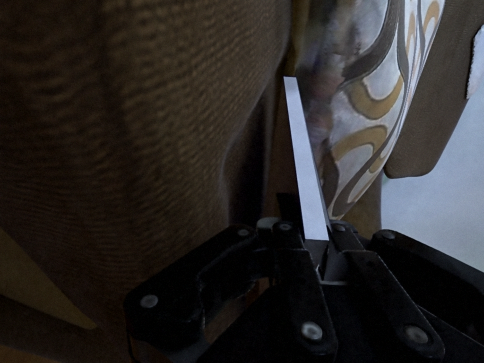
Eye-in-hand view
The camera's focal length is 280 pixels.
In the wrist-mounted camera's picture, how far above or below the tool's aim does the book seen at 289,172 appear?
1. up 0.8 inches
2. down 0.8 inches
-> 1.
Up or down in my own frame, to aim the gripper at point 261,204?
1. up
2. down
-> 2.
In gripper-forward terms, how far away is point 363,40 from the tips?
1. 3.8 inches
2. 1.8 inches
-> 1.
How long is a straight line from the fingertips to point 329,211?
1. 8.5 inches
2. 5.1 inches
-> 1.
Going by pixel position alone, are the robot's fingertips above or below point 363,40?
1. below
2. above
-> 1.
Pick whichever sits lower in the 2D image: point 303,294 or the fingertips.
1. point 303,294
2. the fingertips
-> 1.
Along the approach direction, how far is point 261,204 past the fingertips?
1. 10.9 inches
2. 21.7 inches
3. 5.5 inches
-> 3.
